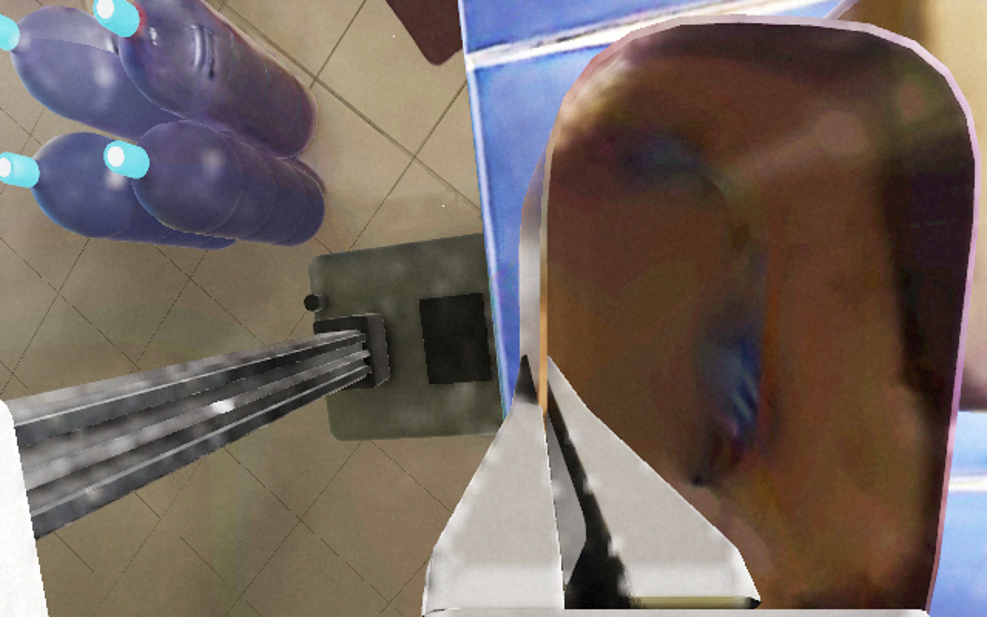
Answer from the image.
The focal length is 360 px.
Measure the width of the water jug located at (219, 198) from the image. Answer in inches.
Best guess: 8.8 inches.
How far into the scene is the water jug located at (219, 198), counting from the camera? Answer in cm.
The camera is 73.8 centimetres from the water jug located at (219, 198).
